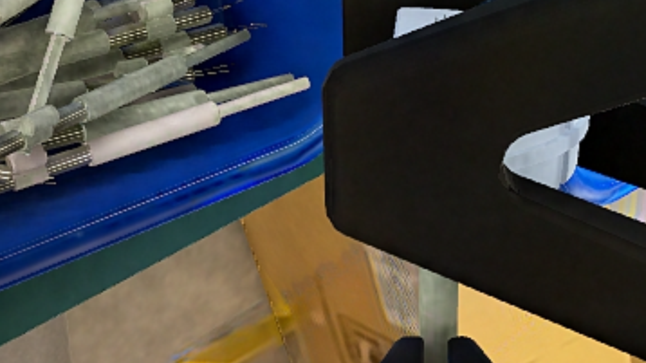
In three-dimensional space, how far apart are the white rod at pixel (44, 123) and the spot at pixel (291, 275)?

0.954 m.

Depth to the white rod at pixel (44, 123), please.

0.198 m.

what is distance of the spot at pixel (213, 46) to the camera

0.236 m.

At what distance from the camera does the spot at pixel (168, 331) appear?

1.157 m.

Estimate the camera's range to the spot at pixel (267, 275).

1.192 m.

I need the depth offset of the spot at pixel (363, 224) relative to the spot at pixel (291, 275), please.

-1.047 m.

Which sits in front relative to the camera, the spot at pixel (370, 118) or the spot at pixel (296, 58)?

The spot at pixel (370, 118).

